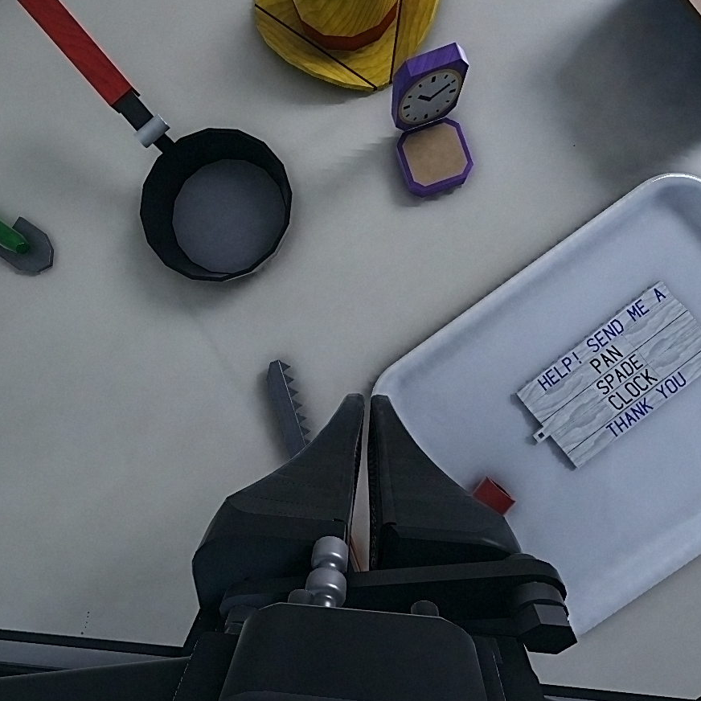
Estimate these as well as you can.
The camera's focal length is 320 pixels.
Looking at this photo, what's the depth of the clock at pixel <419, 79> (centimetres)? ~16.6 cm.
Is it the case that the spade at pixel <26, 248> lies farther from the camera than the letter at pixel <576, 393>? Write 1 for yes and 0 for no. 1
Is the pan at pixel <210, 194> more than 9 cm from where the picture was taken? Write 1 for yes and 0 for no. 1
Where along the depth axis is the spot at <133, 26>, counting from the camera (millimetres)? ~232 mm.
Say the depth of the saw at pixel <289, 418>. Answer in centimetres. ~21.7 cm.
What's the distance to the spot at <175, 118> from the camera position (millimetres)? ~230 mm.
